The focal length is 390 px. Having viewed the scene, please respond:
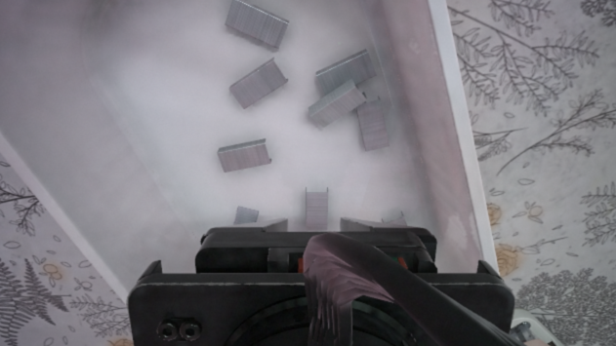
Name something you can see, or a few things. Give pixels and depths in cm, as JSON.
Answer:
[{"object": "grey staples", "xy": [316, 218], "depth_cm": 22.7}]

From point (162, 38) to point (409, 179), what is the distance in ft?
0.49

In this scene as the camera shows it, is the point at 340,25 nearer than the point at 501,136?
Yes

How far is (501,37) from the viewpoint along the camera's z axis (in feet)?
0.62

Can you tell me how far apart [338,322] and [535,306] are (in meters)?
0.27

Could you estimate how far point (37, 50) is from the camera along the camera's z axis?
15.8cm

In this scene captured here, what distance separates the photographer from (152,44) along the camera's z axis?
186 millimetres

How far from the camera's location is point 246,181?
223mm

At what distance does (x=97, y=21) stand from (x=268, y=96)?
0.09 m

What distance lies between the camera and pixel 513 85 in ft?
0.65

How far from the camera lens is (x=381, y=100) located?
0.656 feet

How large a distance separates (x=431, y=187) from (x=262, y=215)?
0.327 feet

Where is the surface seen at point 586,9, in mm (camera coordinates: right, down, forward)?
(130, -77, 182)

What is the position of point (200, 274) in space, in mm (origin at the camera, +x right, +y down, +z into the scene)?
(-29, 27, 104)

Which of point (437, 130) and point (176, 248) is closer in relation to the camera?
point (437, 130)

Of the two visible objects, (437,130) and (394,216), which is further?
(394,216)

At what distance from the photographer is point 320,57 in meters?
0.19

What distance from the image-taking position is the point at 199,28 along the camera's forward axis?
18.3 centimetres
